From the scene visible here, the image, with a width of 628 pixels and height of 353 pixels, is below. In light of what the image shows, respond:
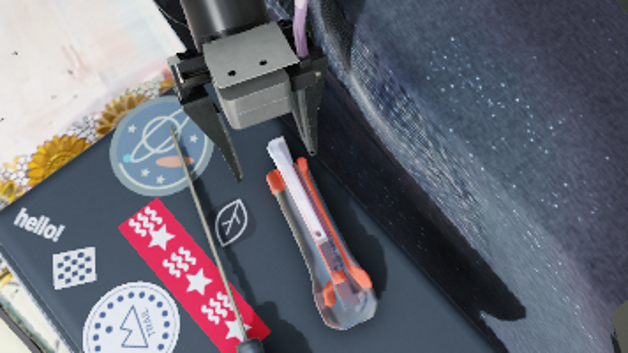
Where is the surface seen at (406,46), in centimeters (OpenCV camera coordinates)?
(7.4, -10.4, 48.1)

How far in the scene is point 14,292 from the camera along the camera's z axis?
53.0cm

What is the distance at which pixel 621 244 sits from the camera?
0.44m

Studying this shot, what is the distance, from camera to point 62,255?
479 mm

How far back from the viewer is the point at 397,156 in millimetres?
566

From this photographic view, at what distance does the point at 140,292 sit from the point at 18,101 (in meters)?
0.25

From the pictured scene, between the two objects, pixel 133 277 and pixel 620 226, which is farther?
pixel 133 277

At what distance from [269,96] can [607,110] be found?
28.3 cm

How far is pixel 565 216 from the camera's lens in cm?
44.4

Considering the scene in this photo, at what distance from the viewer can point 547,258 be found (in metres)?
0.45

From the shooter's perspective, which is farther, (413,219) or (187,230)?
(413,219)

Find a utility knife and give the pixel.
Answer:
(318,235)

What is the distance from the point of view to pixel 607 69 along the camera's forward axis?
1.591 feet

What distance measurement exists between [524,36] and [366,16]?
0.13 metres

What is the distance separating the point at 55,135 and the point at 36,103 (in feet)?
0.13

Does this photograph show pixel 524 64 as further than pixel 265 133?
No

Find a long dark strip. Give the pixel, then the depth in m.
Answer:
(20, 332), 0.513 m

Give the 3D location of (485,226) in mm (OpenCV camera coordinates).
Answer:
(141, 41, 495)

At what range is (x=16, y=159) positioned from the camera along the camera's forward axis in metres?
0.57
